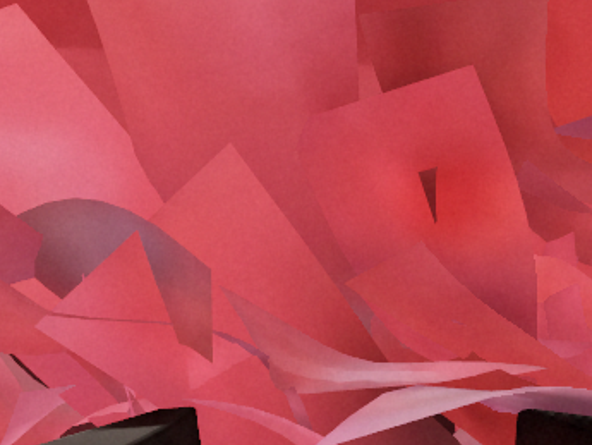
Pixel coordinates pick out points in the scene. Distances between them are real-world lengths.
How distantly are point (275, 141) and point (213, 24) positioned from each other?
1.5 centimetres

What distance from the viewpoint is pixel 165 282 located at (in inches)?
2.83

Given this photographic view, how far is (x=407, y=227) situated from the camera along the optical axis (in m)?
0.079

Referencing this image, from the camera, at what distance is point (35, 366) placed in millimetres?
83

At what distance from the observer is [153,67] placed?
2.84 inches

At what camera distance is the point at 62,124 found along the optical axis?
2.90 inches

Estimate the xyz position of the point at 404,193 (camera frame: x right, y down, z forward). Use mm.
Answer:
(9, -2, 77)

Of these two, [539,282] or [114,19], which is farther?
[539,282]

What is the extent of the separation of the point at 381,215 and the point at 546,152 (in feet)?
0.050

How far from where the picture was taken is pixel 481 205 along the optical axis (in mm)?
72

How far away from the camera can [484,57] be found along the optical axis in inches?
2.65

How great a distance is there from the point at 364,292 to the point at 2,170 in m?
0.035

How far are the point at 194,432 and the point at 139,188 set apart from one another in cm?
2.3

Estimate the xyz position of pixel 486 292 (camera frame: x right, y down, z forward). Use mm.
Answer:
(17, 6, 80)

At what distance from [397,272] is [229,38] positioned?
0.026 metres

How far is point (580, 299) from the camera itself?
8.4 centimetres

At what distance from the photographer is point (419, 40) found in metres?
0.068

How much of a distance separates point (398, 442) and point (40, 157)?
0.052 m

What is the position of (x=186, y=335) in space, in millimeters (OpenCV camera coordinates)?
(-9, 9, 76)
